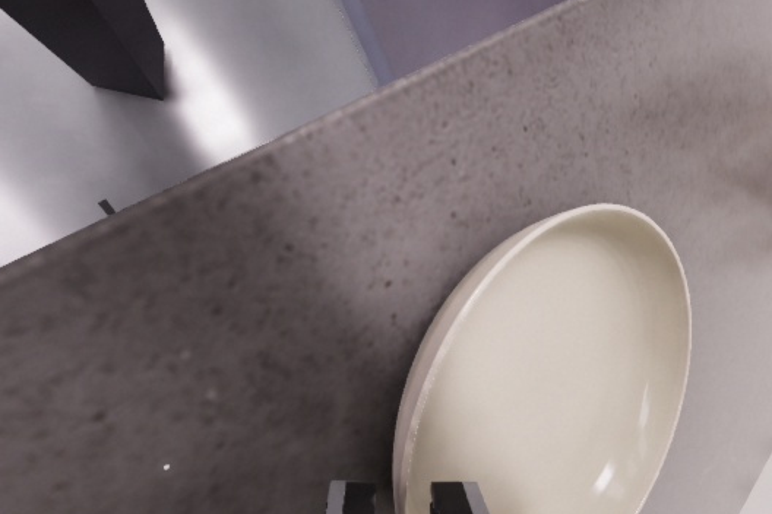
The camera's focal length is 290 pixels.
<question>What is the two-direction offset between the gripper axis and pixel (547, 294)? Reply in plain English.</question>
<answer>To line the gripper up with pixel (547, 294) in its own frame, it should move 3.2 inches to the right and 2.1 inches up.</answer>
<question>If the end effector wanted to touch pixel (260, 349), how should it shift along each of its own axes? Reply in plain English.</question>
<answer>In the end effector's own frame, reaching pixel (260, 349) takes a move of 1.9 inches to the left, 1.9 inches up and 0.3 inches forward.</answer>
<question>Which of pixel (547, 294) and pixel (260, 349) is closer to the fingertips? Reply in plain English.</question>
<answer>Of pixel (547, 294) and pixel (260, 349), the fingertips are closer to pixel (260, 349).</answer>
